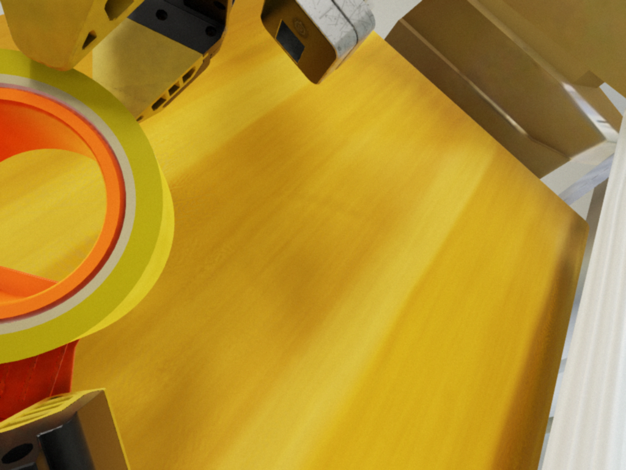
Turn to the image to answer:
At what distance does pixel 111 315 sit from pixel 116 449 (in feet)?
0.14

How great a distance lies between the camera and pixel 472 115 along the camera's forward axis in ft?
2.21

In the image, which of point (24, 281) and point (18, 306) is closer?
point (18, 306)

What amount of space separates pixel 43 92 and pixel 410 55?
62.7 centimetres

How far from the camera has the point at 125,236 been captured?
135mm

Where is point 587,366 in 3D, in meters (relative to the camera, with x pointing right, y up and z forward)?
(0.178, -0.085, 0.267)

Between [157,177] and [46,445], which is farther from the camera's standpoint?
[157,177]

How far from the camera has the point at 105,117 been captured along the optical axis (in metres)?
0.14

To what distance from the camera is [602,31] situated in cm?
54.9

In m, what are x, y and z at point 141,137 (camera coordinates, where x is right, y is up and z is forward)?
(-0.058, 0.033, 0.140)

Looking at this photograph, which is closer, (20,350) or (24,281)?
(20,350)

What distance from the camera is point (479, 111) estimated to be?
2.176 feet

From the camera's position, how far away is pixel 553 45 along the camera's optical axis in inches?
23.08

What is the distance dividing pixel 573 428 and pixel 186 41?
310 millimetres

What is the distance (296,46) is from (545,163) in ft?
1.97

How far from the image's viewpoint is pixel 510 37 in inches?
23.08

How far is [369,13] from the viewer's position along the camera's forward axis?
0.551 ft
